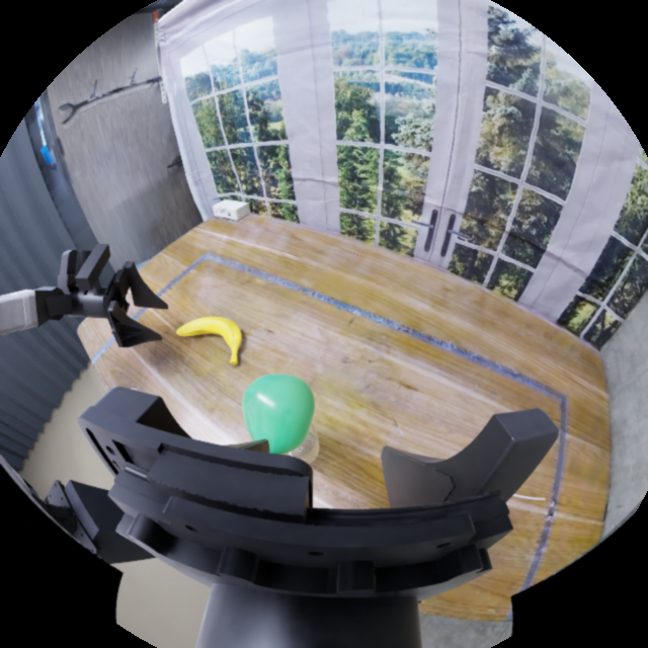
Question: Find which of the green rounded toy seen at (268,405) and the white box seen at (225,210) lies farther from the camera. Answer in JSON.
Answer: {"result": "white box"}

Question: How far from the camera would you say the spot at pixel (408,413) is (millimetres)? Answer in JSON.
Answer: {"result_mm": 390}

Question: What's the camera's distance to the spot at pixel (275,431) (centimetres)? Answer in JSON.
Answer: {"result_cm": 19.0}

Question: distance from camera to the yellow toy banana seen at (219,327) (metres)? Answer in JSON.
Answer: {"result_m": 0.474}

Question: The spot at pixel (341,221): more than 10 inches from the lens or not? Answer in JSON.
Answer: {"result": true}

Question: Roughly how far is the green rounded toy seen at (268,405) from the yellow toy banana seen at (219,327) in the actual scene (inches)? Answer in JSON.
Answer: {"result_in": 13.0}

